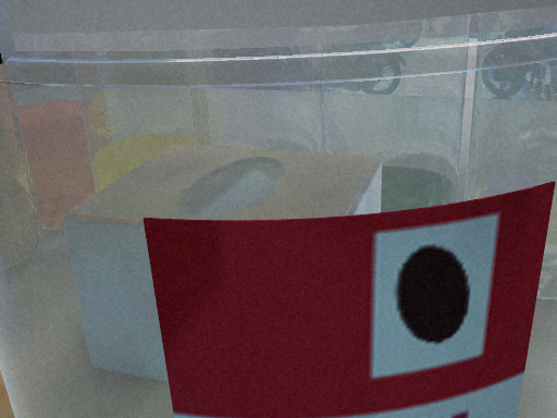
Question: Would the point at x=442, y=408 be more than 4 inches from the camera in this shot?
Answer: no

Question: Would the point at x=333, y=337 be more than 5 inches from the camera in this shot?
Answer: no

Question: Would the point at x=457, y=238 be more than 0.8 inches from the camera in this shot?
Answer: yes

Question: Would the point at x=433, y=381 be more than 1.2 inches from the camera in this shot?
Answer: yes

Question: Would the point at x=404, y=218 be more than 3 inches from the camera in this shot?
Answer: no

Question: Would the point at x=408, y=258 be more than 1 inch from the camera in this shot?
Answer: yes

